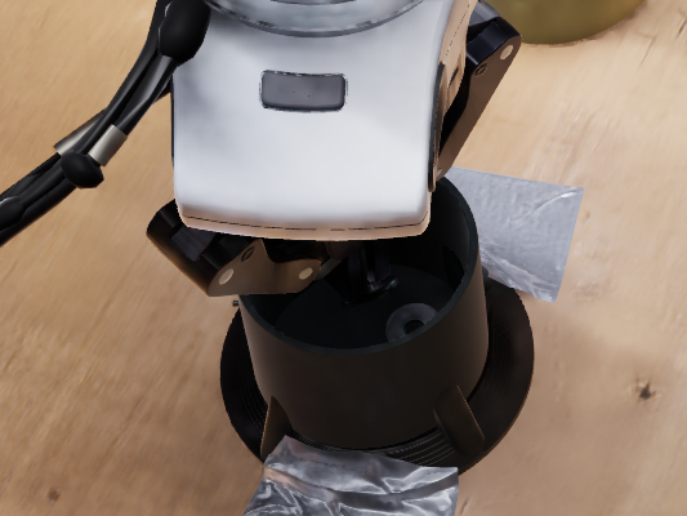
the spot at column 427, row 83 depth (from camera): 73.8 cm
additional distance the spot at column 544, row 493 beyond the spot at column 273, row 34: 22.1 cm
Euclidean distance the spot at column 388, row 370 to the spot at column 272, row 75: 21.2 cm
estimated depth of the spot at column 454, row 288: 100.3 cm
the spot at column 272, row 75 depth value: 73.7 cm
